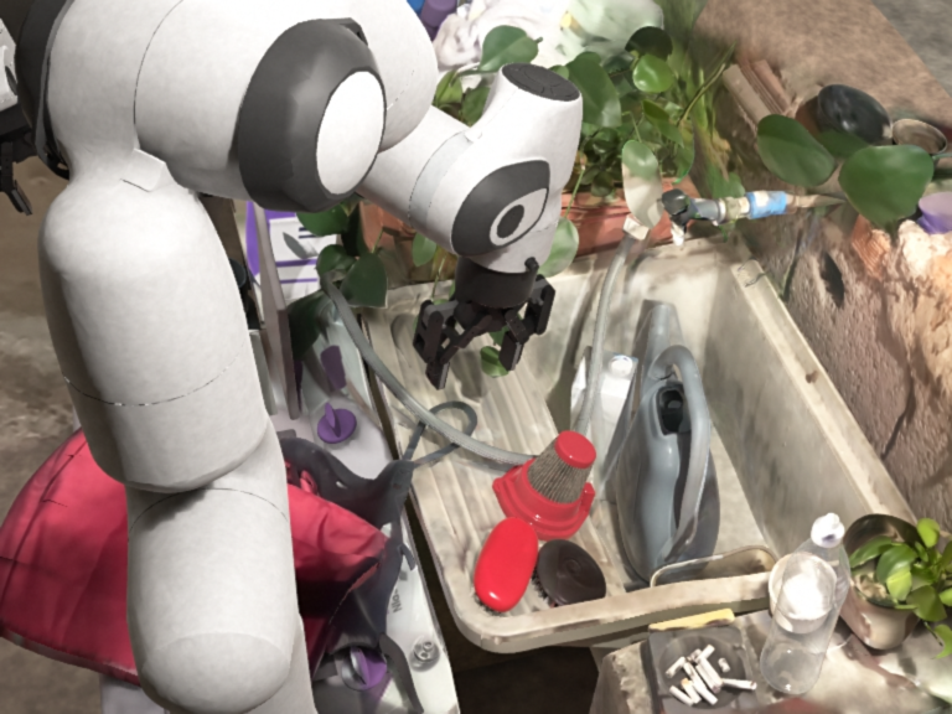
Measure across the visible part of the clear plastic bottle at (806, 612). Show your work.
Real span ~ 5.5 cm
Edges: (776, 602), (836, 622)
Span in pixels = sqrt((836 - 776)**2 + (622 - 602)**2) = 63 px
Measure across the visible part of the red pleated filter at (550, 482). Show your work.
Real span ~ 9.3 cm
Edges: (533, 458), (581, 526)
Span in pixels = sqrt((581 - 533)**2 + (526 - 458)**2) = 83 px
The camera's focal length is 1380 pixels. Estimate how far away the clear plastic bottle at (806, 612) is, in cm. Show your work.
Depth = focal length * real span / span in pixels = 1380 * 5.5 / 63 = 120.5 cm
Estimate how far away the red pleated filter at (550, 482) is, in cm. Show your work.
Depth = focal length * real span / span in pixels = 1380 * 9.3 / 83 = 154.6 cm
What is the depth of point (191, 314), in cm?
74.8
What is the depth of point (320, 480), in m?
1.511
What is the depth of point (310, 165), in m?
0.713
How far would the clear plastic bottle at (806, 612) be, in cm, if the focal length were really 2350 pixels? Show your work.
Depth = focal length * real span / span in pixels = 2350 * 5.5 / 63 = 205.2 cm
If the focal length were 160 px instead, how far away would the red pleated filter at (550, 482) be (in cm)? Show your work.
Depth = focal length * real span / span in pixels = 160 * 9.3 / 83 = 17.9 cm
